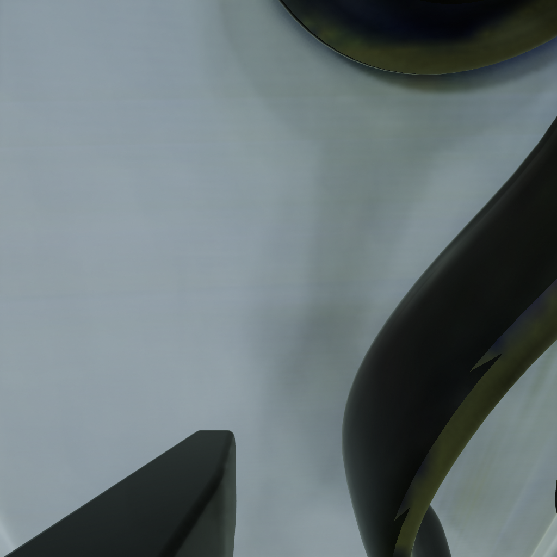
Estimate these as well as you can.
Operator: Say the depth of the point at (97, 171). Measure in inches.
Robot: About 4.1 inches from the camera.
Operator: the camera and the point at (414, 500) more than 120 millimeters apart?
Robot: no
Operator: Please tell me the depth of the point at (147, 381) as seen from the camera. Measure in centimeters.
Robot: 13.8 centimeters or so.
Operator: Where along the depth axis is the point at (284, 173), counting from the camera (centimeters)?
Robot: Estimated at 10.7 centimeters.
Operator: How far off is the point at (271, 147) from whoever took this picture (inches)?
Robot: Depth: 4.1 inches.
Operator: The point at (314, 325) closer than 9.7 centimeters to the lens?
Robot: no
